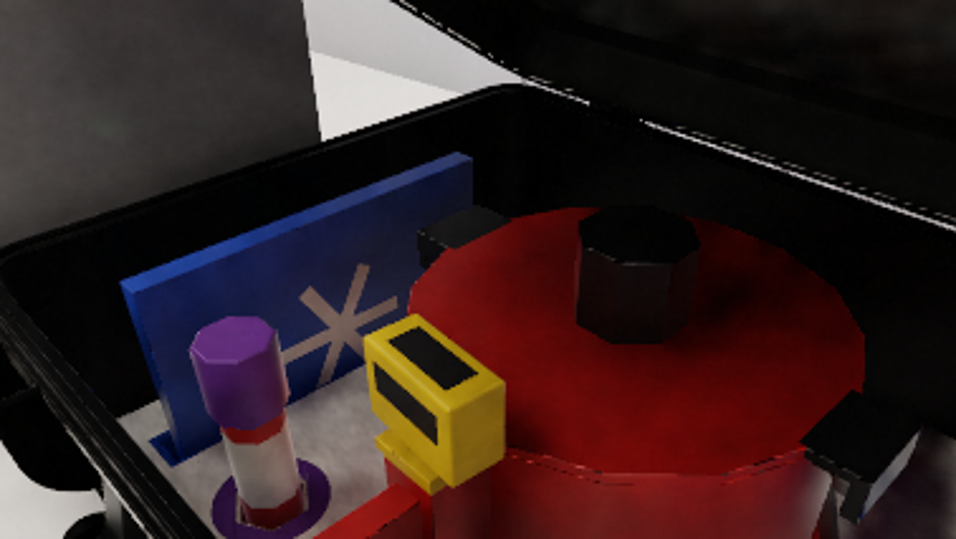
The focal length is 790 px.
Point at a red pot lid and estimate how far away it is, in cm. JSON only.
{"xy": [759, 355], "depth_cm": 18.9}
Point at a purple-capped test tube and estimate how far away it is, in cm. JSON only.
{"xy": [254, 441], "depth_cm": 20.0}
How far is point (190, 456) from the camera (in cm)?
23.7
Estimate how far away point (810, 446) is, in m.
0.165
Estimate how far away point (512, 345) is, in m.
0.193
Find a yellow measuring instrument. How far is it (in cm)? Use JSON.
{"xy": [431, 401], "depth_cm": 14.6}
